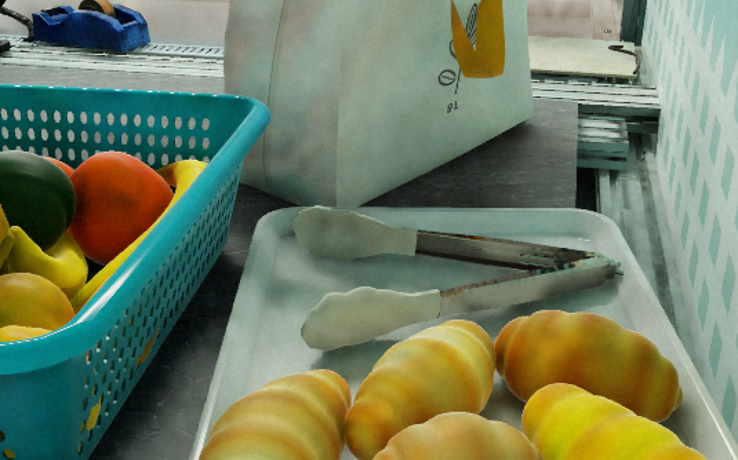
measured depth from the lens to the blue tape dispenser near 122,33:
1157 millimeters.
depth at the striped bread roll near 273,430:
394 millimeters.
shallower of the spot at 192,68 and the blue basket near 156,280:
The blue basket near 156,280.
